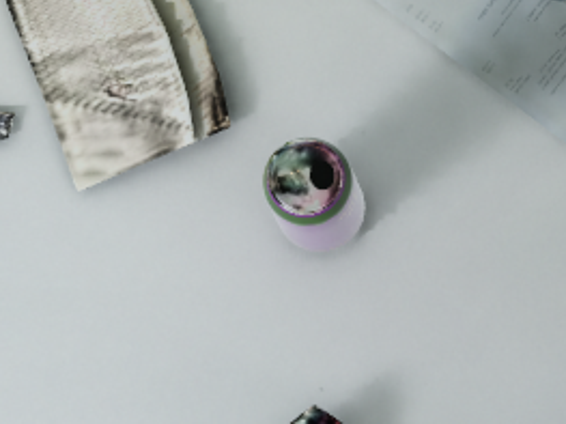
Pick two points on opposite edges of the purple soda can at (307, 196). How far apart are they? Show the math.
Actual span ≈ 6.5 cm
Opposite edges: (273, 214), (353, 174)
Span in the image = √((353 - 273)² + (214 - 174)²) = 89 px
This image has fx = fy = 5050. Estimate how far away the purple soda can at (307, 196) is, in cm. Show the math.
Distance from the camera = focal length · actual span / span in the image = 5050 · 6.5 / 89 = 368.8 cm
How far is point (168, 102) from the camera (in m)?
3.765
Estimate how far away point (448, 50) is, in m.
3.759
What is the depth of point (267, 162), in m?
3.649
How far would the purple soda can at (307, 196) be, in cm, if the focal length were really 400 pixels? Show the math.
Distance from the camera = focal length · actual span / span in the image = 400 · 6.5 / 89 = 29.2 cm
